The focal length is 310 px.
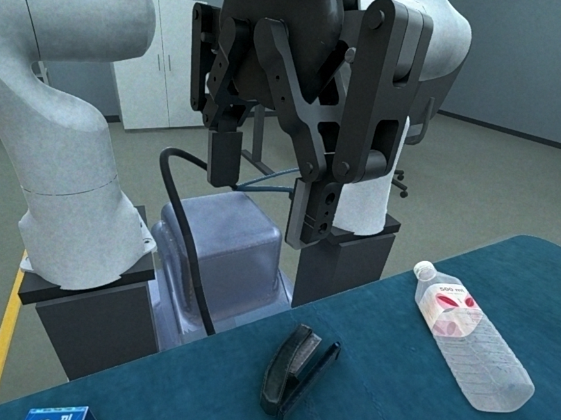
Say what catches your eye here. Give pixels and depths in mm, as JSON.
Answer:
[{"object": "clear plastic bottle", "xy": [467, 336], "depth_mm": 365}, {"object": "black stapler", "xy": [283, 390], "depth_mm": 314}]

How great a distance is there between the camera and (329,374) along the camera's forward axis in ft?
1.191

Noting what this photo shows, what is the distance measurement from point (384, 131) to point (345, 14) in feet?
0.146

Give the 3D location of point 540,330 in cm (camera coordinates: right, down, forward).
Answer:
(39.4, 18.3, 46.7)

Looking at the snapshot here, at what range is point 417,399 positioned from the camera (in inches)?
13.74

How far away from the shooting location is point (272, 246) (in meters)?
0.576

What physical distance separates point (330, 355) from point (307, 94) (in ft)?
1.033

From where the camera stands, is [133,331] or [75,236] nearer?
[75,236]

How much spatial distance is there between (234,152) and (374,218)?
18.18 inches

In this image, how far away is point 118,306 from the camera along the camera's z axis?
45.4cm

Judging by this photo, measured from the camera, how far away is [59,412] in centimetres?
25.5

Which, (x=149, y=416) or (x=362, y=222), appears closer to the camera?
(x=149, y=416)

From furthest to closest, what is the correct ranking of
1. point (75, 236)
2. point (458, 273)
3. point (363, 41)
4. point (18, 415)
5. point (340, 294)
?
1. point (458, 273)
2. point (340, 294)
3. point (75, 236)
4. point (18, 415)
5. point (363, 41)

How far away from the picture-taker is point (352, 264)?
64.7 centimetres

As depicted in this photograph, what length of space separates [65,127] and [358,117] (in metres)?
0.349

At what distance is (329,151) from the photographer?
5.78 inches

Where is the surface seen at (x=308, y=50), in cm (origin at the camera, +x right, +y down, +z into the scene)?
(1.1, -6.2, 12.2)

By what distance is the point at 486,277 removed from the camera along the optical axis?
1.853 feet
